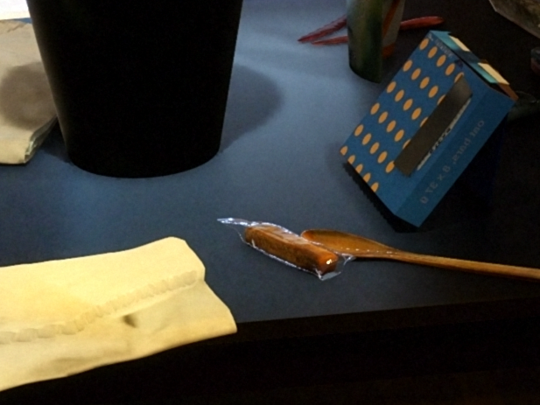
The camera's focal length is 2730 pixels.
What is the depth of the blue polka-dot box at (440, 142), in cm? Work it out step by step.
Physical size: about 17.3 cm
Opposite edges: (389, 209), (496, 70)
Size in pixels = sqrt((496 - 389)^2 + (209 - 70)^2) = 175 px
Distance from the camera = focal length * physical size / size in pixels = 2730 * 17.3 / 175 = 269.9 cm
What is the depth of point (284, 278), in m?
2.668
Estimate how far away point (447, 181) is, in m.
2.726
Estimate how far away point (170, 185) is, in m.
2.908
